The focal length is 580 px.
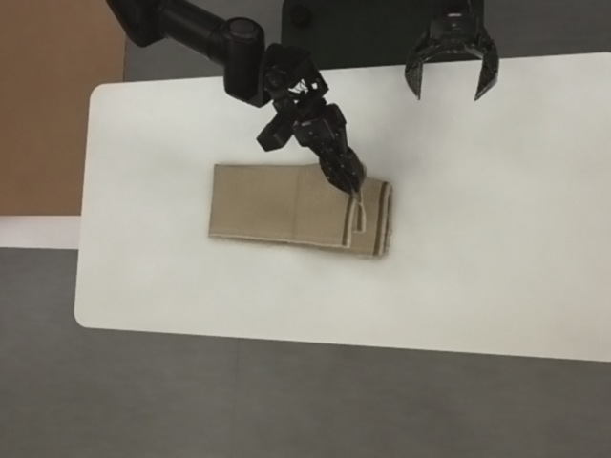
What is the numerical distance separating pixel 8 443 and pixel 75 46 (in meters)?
1.624

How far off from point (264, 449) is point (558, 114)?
1492 mm

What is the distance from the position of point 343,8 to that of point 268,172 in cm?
76.4

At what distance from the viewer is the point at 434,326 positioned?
1.170 m

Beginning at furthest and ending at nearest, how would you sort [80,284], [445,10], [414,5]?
[414,5] → [80,284] → [445,10]

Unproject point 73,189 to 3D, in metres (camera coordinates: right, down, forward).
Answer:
(-0.933, -0.159, 2.345)

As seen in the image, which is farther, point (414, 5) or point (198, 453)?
point (198, 453)

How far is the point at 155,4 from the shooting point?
104.1 centimetres

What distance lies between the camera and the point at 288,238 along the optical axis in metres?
1.251

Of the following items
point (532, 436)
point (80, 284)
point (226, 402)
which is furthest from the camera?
point (226, 402)

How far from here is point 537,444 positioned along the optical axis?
182.7 cm

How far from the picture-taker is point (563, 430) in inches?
71.30

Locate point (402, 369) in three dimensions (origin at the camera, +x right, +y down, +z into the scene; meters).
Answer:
(0.324, 0.471, 1.954)

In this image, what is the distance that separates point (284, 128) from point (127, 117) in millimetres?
625

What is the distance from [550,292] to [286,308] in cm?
52.9

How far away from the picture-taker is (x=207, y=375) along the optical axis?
6.992 feet

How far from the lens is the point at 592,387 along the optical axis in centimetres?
180.1

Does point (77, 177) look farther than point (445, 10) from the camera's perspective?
Yes

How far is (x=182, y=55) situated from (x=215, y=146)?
1.087 metres

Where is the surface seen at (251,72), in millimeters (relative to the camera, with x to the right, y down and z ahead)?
(-92, -268, 1002)

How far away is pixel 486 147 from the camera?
3.867ft

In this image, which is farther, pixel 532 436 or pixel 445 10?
pixel 532 436

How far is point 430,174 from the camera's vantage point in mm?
1203
